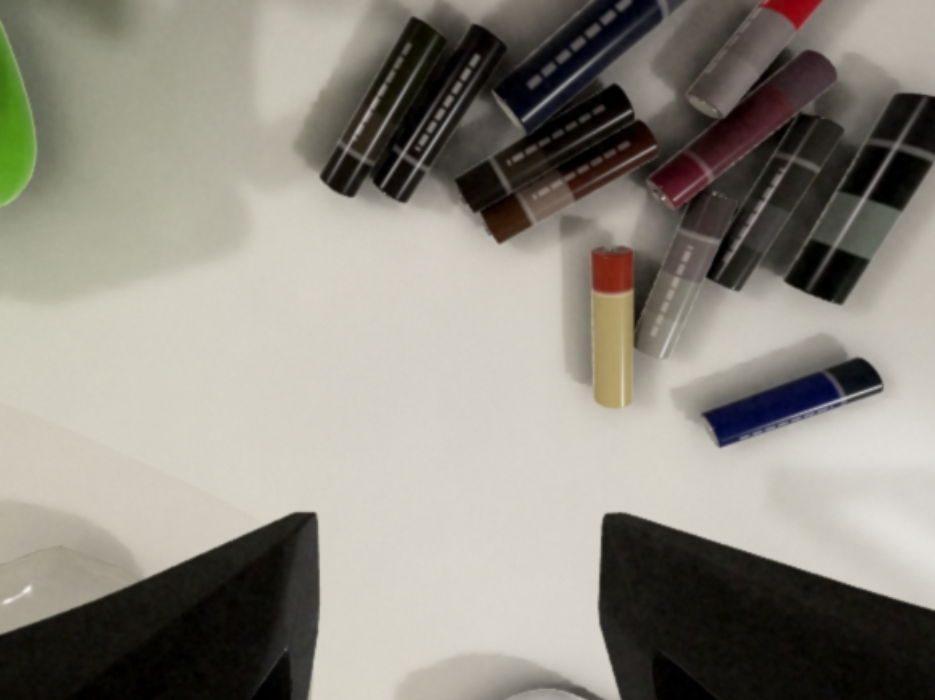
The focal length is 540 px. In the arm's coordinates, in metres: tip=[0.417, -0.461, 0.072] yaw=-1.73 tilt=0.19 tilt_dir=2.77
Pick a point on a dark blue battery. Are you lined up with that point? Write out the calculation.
Dark blue battery: pixel (720, 423)
Going straight down, the gripper lands at: (448, 304)
Offset right in the picture ≈ 0.075 m
Offset up in the picture ≈ -0.030 m
Picture right, in the arm's axes = (cos(yaw), sin(yaw)) = (cos(-1.73), sin(-1.73)) = (-0.159, -0.987)
Picture up, in the arm's axes = (-sin(yaw), cos(yaw)) = (0.987, -0.159)
Move = offset right · picture right + offset up · picture up = 0.075 · (-0.159, -0.987) + (-0.030) · (0.987, -0.159) = (-0.042, -0.069) m
Target = tip + move = (0.417, -0.461) + (-0.042, -0.069) = (0.375, -0.530) m
Length of the move = √((-0.042)² + (-0.069)²) = 0.081 m
Lined up (within 0.02 m)? 0.081 ≥ 0.02, so no
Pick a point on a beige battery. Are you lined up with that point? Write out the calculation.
Beige battery: pixel (608, 366)
Going straight down, the gripper lands at: (448, 304)
Offset right in the picture ≈ 0.042 m
Offset up in the picture ≈ -0.013 m
Picture right, in the arm's axes = (cos(yaw), sin(yaw)) = (cos(-1.73), sin(-1.73)) = (-0.159, -0.987)
Picture up, in the arm's axes = (-sin(yaw), cos(yaw)) = (0.987, -0.159)
Move = offset right · picture right + offset up · picture up = 0.042 · (-0.159, -0.987) + (-0.013) · (0.987, -0.159) = (-0.020, -0.039) m
Target = tip + move = (0.417, -0.461) + (-0.020, -0.039) = (0.397, -0.500) m
Length of the move = √((-0.020)² + (-0.039)²) = 0.044 m
Lined up (within 0.02 m)? 0.044 ≥ 0.02, so no
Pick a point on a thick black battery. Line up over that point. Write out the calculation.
Thick black battery: pixel (873, 217)
Going straight down, the gripper lands at: (448, 304)
Offset right in the picture ≈ 0.097 m
Offset up in the picture ≈ 0.029 m
Picture right, in the arm's axes = (cos(yaw), sin(yaw)) = (cos(-1.73), sin(-1.73)) = (-0.159, -0.987)
Picture up, in the arm's axes = (-sin(yaw), cos(yaw)) = (0.987, -0.159)
Move = offset right · picture right + offset up · picture up = 0.097 · (-0.159, -0.987) + 0.029 · (0.987, -0.159) = (0.013, -0.100) m
Target = tip + move = (0.417, -0.461) + (0.013, -0.100) = (0.430, -0.561) m
Length of the move = √(0.013² + (-0.100)²) = 0.101 m
Lined up before moving (within 0.02 m)? 0.101 ≥ 0.02, so no
